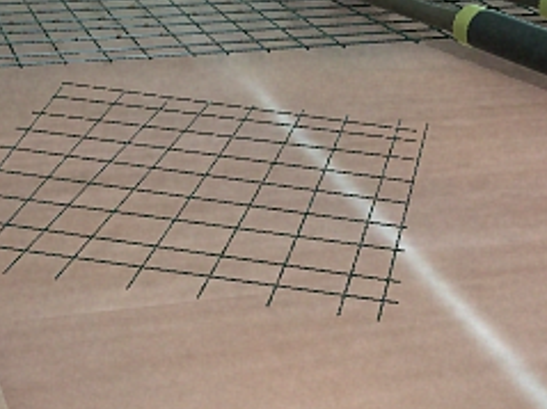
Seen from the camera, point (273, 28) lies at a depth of 0.382 metres.
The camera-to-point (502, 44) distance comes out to 0.351 metres.
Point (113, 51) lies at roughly 0.351 metres from the camera.
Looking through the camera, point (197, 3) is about 0.407 metres away.
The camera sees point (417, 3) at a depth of 0.381 metres.
